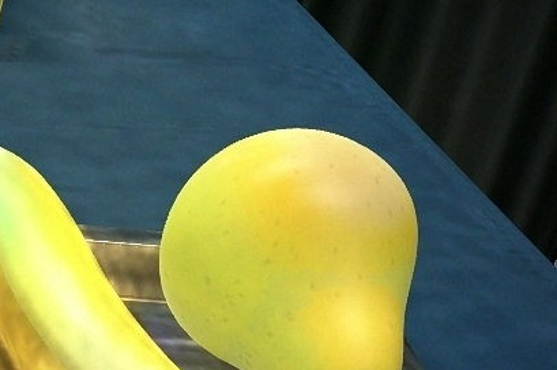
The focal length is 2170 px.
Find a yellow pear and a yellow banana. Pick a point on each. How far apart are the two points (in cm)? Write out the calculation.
Yellow pear: pixel (297, 226), depth ~ 60.4 cm
Yellow banana: pixel (48, 263), depth ~ 61.0 cm
Offset in the image plane ~ 7.0 cm
Depth offset = 61.0 - 60.4 = 0.6 cm
Distance = sqrt(offset in the image plane**2 + depth offset**2) = sqrt(7.0**2 + 0.6**2) = 7.0 cm
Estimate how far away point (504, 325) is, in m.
0.720
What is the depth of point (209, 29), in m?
0.868
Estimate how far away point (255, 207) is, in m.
0.606
